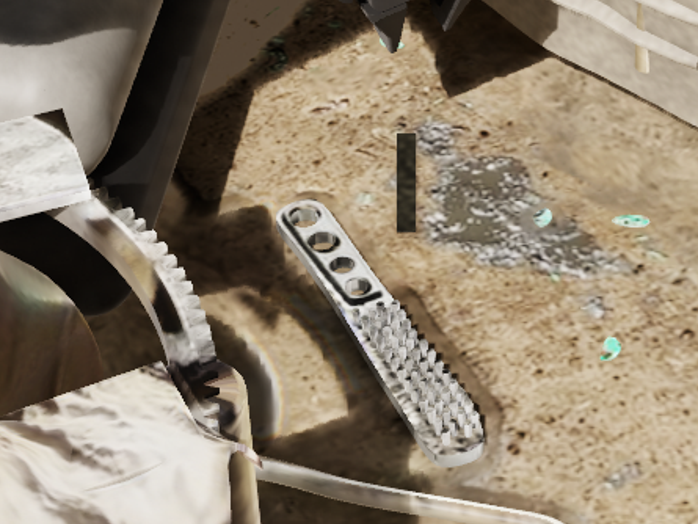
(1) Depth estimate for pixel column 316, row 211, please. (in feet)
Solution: 5.7
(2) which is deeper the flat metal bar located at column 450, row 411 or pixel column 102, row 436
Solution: flat metal bar located at column 450, row 411
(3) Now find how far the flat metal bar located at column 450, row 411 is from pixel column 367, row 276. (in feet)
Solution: 0.4
